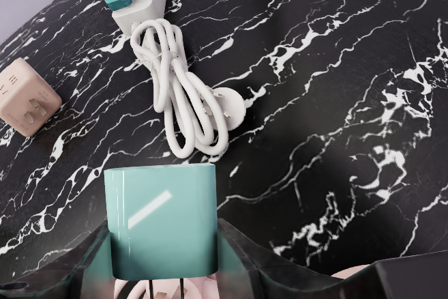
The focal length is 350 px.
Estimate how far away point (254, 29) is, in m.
0.301
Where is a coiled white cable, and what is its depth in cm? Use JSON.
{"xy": [221, 111], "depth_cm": 23.7}
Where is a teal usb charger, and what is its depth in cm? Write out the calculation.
Position in the image: (183, 211)
Endpoints: (159, 165), (165, 279)
Span in the image = √((165 - 159)² + (279 - 165)²) = 114 px
True span ≈ 4.2 cm
Depth = focal length · true span / span in the image = 350 · 4.2 / 114 = 12.9 cm
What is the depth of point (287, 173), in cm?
23.7
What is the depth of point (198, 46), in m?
0.317
